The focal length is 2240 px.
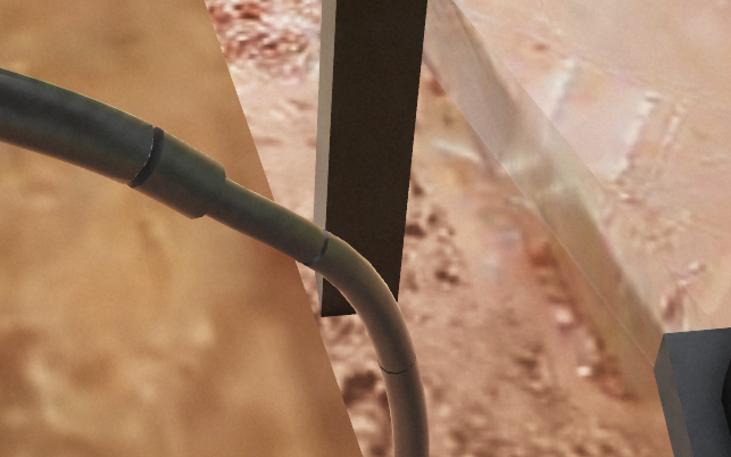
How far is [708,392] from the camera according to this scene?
0.380m

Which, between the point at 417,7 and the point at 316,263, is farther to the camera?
the point at 417,7

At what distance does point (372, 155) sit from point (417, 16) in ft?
0.366

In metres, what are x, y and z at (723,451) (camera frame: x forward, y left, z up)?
(0.373, -0.060, -0.037)

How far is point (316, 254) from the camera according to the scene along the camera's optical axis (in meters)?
0.400

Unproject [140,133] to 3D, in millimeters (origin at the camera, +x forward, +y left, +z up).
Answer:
(372, 37, 16)

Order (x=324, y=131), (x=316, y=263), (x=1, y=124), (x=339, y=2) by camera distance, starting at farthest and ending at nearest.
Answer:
(x=324, y=131), (x=339, y=2), (x=316, y=263), (x=1, y=124)

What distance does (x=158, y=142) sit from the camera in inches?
14.78

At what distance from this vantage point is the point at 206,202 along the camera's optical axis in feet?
1.249

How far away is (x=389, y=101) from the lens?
1138mm

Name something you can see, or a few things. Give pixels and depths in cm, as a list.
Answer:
- black power cord (123, 149): 37.0 cm

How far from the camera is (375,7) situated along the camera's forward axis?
1.075 metres

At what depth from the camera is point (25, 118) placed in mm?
365

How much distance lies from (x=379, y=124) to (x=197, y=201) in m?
0.774

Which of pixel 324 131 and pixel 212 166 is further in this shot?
pixel 324 131

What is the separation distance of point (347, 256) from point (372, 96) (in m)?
0.731

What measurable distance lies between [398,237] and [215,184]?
2.822 feet

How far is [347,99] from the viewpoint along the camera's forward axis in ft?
3.711
